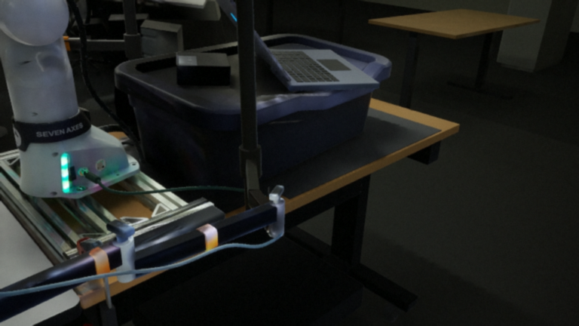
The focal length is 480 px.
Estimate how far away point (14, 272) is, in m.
0.781
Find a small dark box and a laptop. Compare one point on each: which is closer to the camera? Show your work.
Small dark box: pixel (209, 65), depth ≈ 104.9 cm
Laptop: pixel (335, 76), depth ≈ 115.7 cm
Comparison: 104.9 < 115.7
Closer to the camera: small dark box
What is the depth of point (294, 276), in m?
1.601
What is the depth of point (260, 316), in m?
1.427
